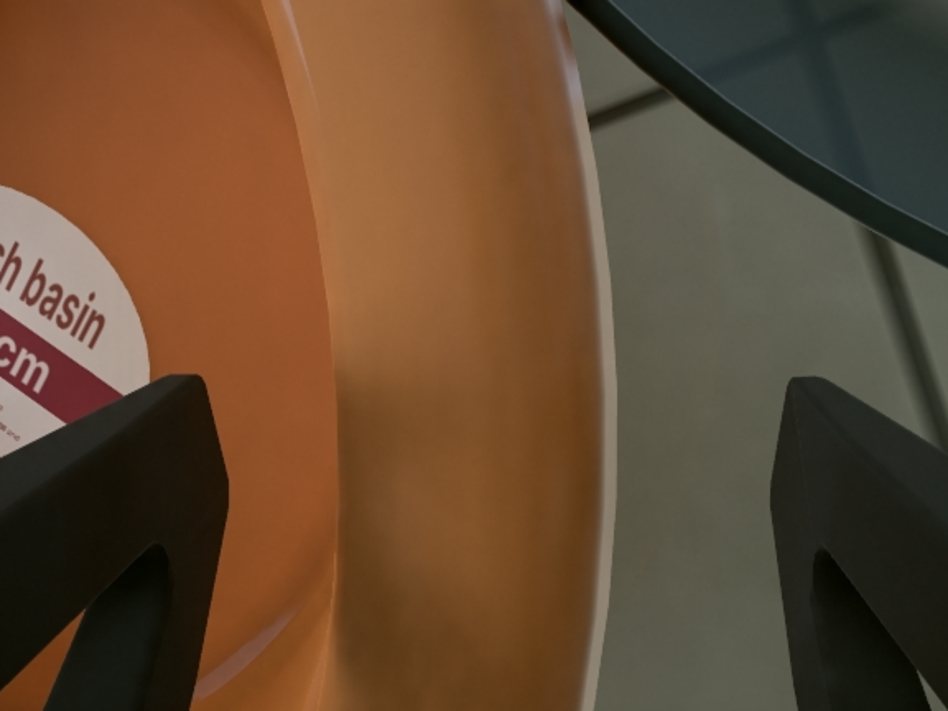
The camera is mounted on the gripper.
Is the pointing axis of your fingers within 2cm of the surface at (341,74)?
=> no
How far are the pincers' tips from the surface at (239,390)?
=> about 13.6cm
How far left or right should I steer the arm to line up with the surface at (181,127)?
=> 7.1cm to the left
Along the gripper's pointing direction, how far is the fingertip plane from the surface at (341,74)?
=> about 1.1cm
if the hand moves 25cm straight ahead, does it still fall short of the surface at (181,127)
=> no
